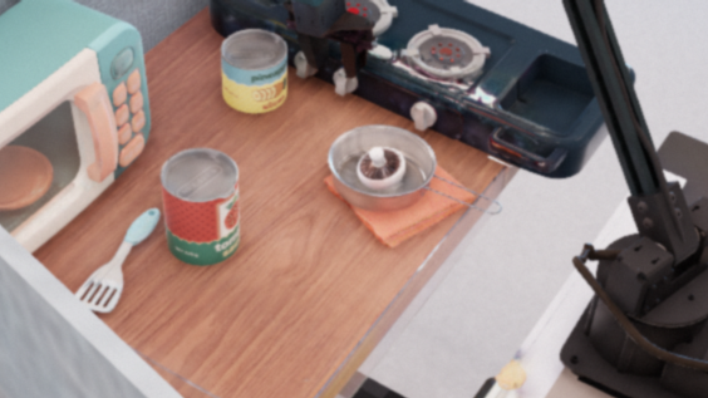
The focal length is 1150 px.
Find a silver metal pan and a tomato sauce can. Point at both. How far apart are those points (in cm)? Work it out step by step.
Silver metal pan: at (399, 200), depth ≈ 104.1 cm
Tomato sauce can: at (187, 192), depth ≈ 97.1 cm
Gap across the image ≈ 18.2 cm
Depth gap = 104.1 - 97.1 = 7.0 cm
Distance = √(gap across the image² + depth gap²) = √(18.2² + 7.0²) = 19.5 cm
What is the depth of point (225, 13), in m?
1.216
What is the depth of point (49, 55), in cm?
96.4
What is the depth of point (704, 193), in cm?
111.3
